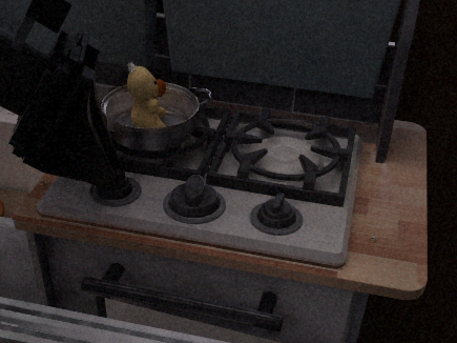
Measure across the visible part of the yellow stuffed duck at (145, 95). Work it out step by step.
True size ≈ 3.1 cm
Edges: (131, 95), (162, 95)
Apparent size = 162 - 131 = 31 px
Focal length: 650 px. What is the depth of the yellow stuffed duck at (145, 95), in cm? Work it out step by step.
Depth = focal length × true size / apparent size = 650 × 3.1 / 31 = 65.0 cm
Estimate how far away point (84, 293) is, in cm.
70.6
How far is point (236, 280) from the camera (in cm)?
62.1
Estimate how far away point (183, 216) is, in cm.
60.1
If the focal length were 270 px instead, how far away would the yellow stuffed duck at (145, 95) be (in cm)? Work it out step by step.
Depth = focal length × true size / apparent size = 270 × 3.1 / 31 = 27.0 cm
